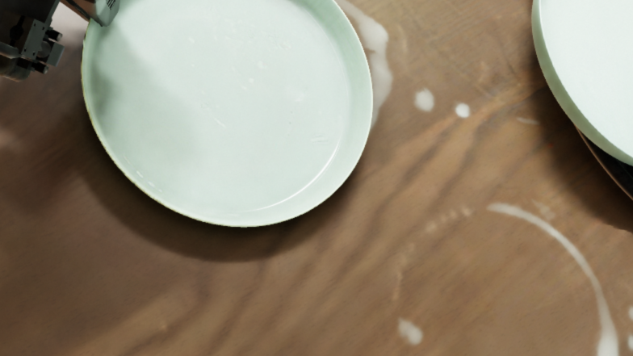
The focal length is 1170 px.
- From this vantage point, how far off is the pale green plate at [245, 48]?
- Approx. 73.6 centimeters.
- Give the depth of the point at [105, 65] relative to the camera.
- Approx. 70.0 centimeters.
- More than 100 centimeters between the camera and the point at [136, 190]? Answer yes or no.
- No.
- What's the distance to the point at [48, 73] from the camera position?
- Approx. 69.4 centimeters.
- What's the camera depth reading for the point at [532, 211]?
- Approx. 78.0 centimeters.
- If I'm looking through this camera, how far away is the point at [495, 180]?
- Approx. 77.8 centimeters.
